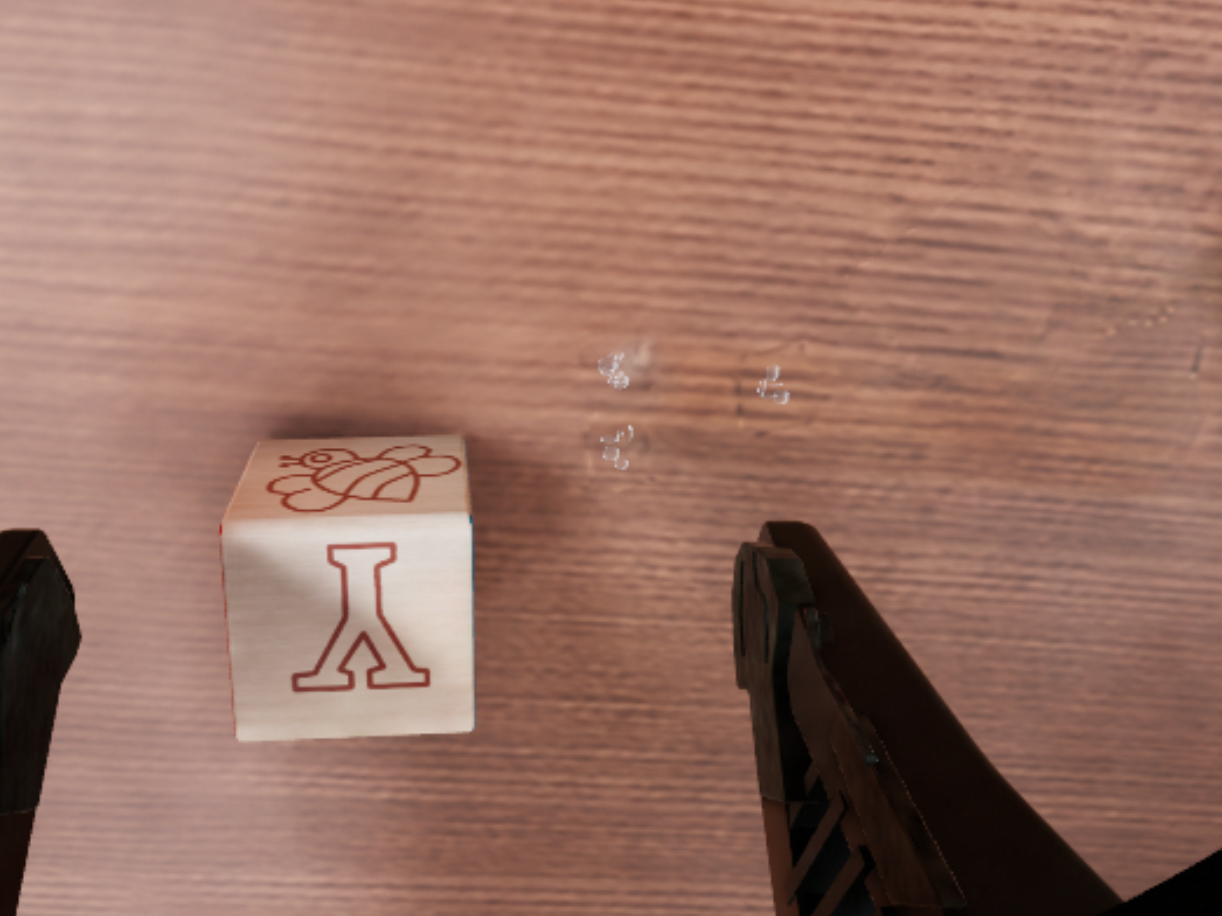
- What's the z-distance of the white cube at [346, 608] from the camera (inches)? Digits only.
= 4.9
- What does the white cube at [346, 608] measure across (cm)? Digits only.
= 2.9
